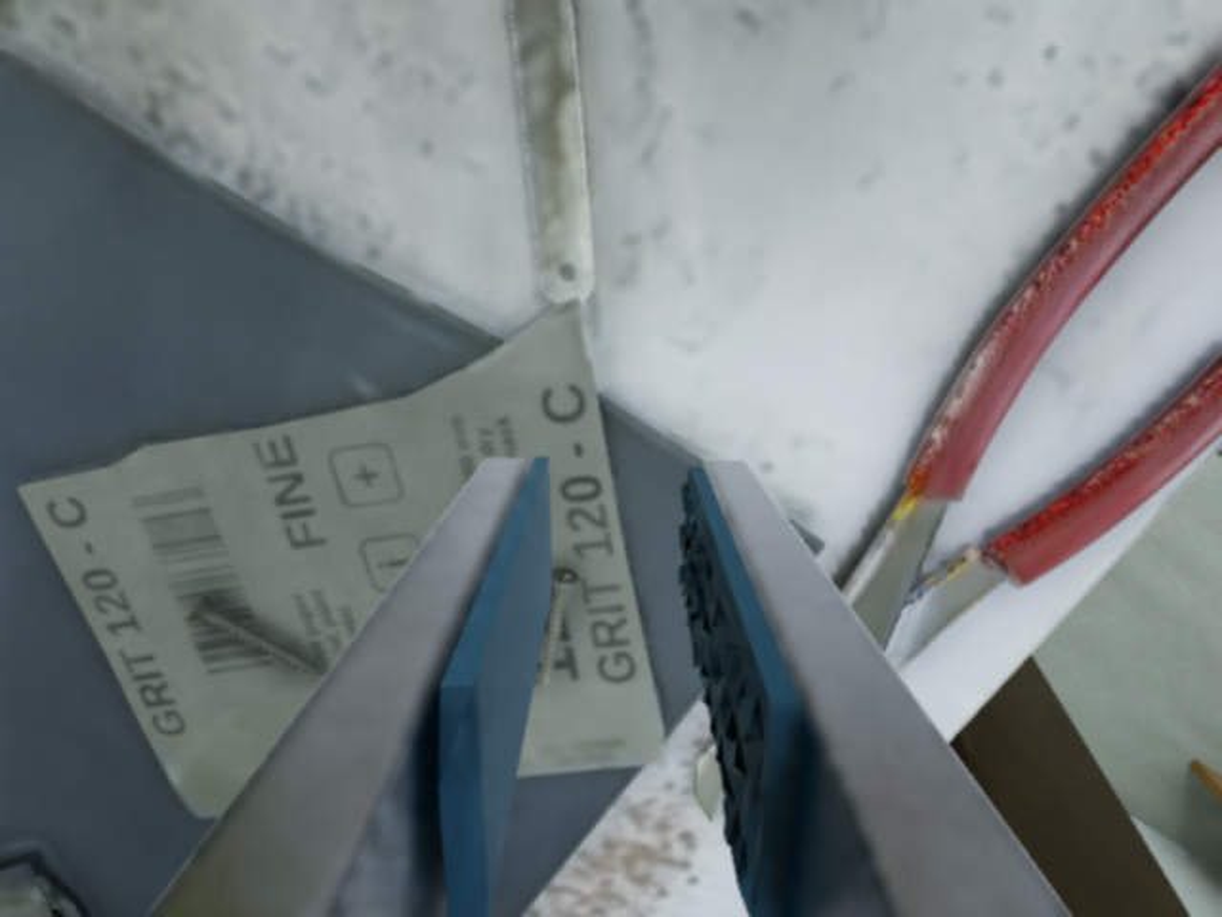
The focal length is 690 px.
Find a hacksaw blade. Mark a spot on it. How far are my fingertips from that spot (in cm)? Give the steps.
Where the fingertips would meet: pixel (615, 526), depth ≈ 9.6 cm
Hacksaw blade: pixel (554, 125), depth ≈ 14.8 cm
Ahead = object depth - fingertip depth = 14.8 - 9.6 = 5.2 cm
Right of the fingertips ≈ -1.3 cm
Down from the fingertips ≈ -8.0 cm
Distance = sqrt(ahead^2 + right^2 + down^2) = sqrt(5.2^2 + (-1.3)^2 + (-8.0)^2) = 9.6 cm
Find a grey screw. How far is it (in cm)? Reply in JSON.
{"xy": [558, 608], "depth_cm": 17.9}
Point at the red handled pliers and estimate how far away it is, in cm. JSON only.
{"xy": [1077, 276], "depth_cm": 14.7}
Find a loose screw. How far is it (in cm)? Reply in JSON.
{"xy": [224, 621], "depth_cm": 18.3}
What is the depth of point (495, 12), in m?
0.143
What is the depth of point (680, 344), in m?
0.166
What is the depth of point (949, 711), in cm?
20.0
